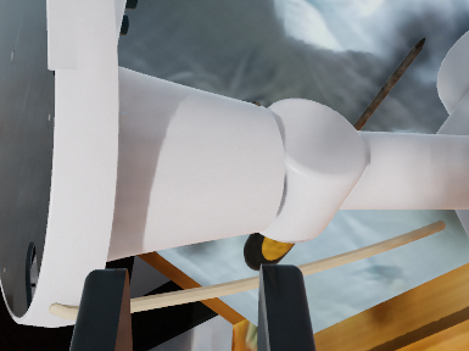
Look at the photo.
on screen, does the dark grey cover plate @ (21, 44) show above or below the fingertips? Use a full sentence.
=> In the 2D image, the dark grey cover plate @ (21, 44) is above the fingertips.
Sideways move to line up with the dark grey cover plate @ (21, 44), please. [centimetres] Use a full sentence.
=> The lateral move that lines the hand up with the dark grey cover plate @ (21, 44) is 7.5 centimetres left.
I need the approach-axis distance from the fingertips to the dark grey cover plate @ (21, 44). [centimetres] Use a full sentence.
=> Counting only the direction the gripper points, the dark grey cover plate @ (21, 44) is ahead of the jaw tips by 21.4 centimetres.
